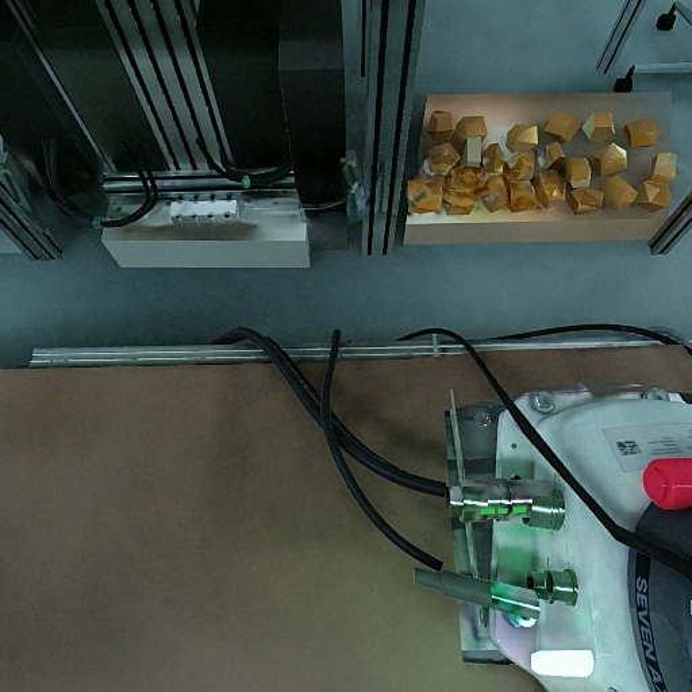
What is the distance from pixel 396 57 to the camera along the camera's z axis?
83.8 cm

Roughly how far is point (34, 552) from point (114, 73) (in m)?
0.993

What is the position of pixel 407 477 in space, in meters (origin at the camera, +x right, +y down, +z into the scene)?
(0.036, 0.077, 0.298)

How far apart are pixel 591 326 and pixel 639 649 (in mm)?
270

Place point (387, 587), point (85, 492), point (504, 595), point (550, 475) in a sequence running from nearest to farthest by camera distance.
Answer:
point (504, 595), point (550, 475), point (387, 587), point (85, 492)

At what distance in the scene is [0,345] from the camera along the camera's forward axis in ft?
4.092

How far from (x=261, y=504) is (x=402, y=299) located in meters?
0.977

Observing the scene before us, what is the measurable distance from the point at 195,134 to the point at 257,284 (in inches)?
14.71

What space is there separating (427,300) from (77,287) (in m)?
0.897

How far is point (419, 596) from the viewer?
0.330 m

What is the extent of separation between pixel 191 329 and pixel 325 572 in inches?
39.75

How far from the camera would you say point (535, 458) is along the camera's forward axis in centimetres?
33.9

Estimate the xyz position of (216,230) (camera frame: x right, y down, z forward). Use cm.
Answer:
(-31.4, -28.1, 124.3)

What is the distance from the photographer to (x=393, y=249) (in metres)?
1.351

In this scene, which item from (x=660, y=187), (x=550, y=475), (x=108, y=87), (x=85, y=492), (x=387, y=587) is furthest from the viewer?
(x=660, y=187)

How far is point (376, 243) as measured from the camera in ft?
4.249

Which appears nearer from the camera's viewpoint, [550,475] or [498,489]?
[498,489]

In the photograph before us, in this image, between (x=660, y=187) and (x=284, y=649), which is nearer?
(x=284, y=649)

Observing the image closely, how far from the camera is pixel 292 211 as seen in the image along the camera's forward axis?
126.5 cm

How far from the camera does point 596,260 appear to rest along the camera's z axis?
1.327 meters

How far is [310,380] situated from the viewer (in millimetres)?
395

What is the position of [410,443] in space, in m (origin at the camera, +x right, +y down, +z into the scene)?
(0.047, 0.071, 0.373)

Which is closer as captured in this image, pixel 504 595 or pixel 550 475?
pixel 504 595
